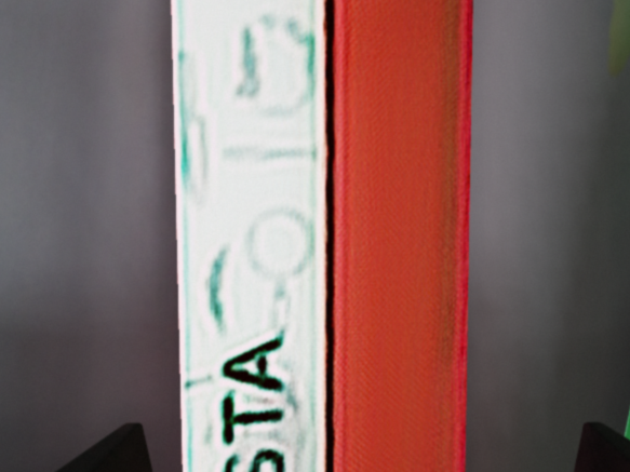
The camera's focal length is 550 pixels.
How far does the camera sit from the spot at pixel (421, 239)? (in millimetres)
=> about 119 millimetres
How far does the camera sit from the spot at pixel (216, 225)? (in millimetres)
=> about 111 millimetres
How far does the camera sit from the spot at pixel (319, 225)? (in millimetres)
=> about 115 millimetres
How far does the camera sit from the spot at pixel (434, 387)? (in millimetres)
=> about 122 millimetres
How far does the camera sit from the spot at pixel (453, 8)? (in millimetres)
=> about 116 millimetres
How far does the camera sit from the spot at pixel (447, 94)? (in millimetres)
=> about 118 millimetres
